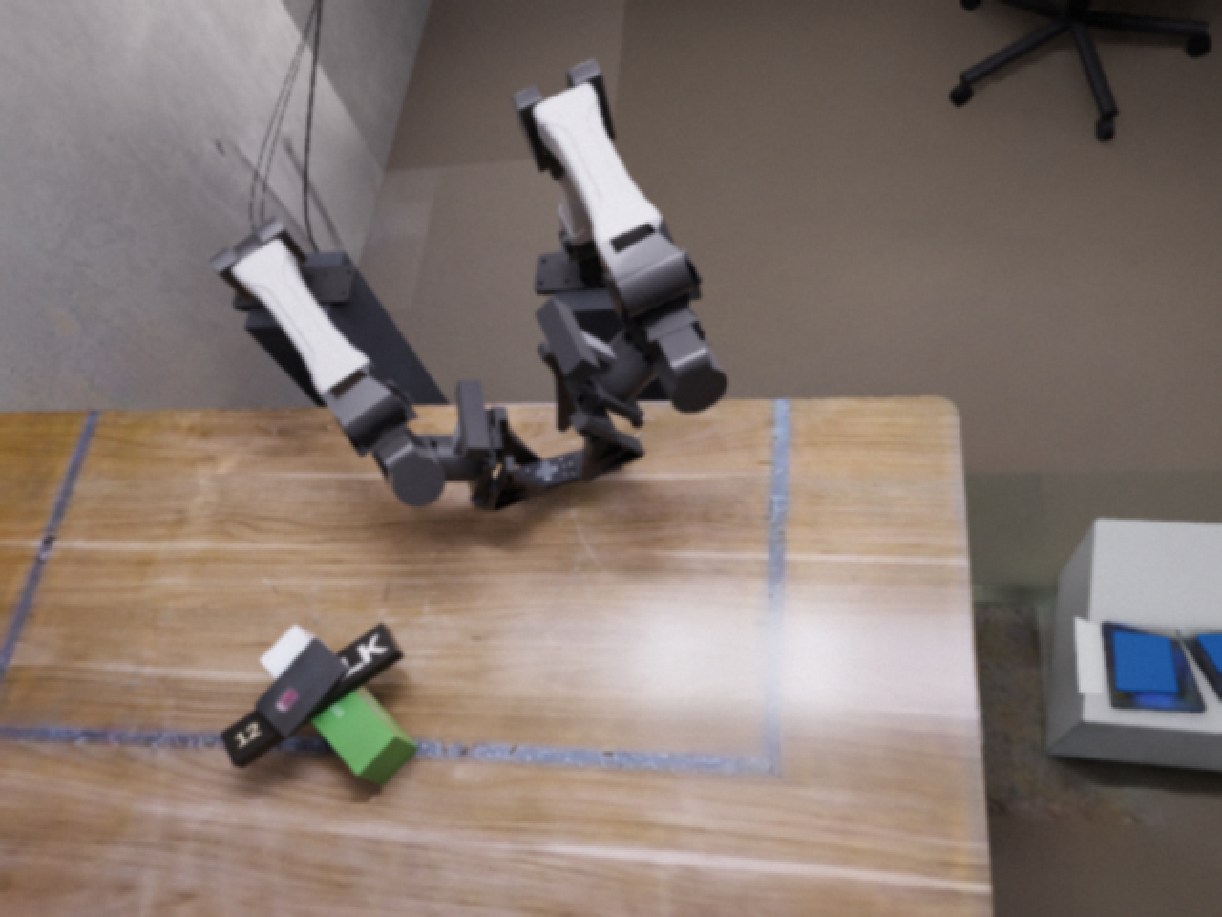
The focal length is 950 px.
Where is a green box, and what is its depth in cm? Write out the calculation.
Location: (380, 740)
Edges: (335, 703), (396, 771)
Size in pixels = sqrt((396 - 335)^2 + (771 - 703)^2) = 91 px
Real size: about 10.9 cm
Distance from the camera = focal length * real size / size in pixels = 950 * 10.9 / 91 = 113.8 cm
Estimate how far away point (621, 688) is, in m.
1.111
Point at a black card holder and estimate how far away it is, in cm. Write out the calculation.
Location: (304, 681)
Edges: (271, 722), (333, 652)
Size in pixels = sqrt((333 - 271)^2 + (722 - 652)^2) = 94 px
Real size: about 10.0 cm
Distance from the camera = focal length * real size / size in pixels = 950 * 10.0 / 94 = 101.1 cm
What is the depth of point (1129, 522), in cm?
164.8
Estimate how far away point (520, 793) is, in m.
1.079
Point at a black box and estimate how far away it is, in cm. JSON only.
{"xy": [365, 658], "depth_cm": 109.0}
